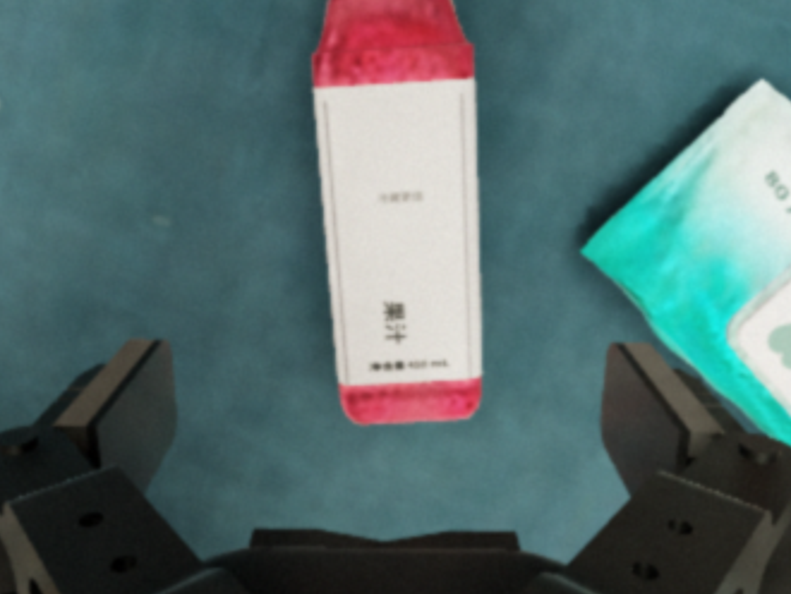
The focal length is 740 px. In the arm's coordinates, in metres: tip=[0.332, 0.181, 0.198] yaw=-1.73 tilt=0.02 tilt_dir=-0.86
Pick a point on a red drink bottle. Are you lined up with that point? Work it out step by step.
Red drink bottle: pixel (370, 142)
Spot straight below the gripper: (386, 240)
Offset right in the image ≈ -0.006 m
Offset up in the image ≈ 0.035 m
Image right, in the arm's axes = (cos(yaw), sin(yaw)) = (cos(-1.73), sin(-1.73)) = (-0.159, -0.987)
Image up, in the arm's axes = (-sin(yaw), cos(yaw)) = (0.987, -0.159)
Move = offset right × image right + offset up × image up = -0.006 × (-0.159, -0.987) + 0.035 × (0.987, -0.159) = (0.035, 0.000) m
Target = tip + move = (0.332, 0.181) + (0.035, 0.000) = (0.367, 0.181) m
Length of the move = √(0.035² + 0.000²) = 0.035 m
Lined up (within 0.02 m)? 0.035 ≥ 0.02, so no
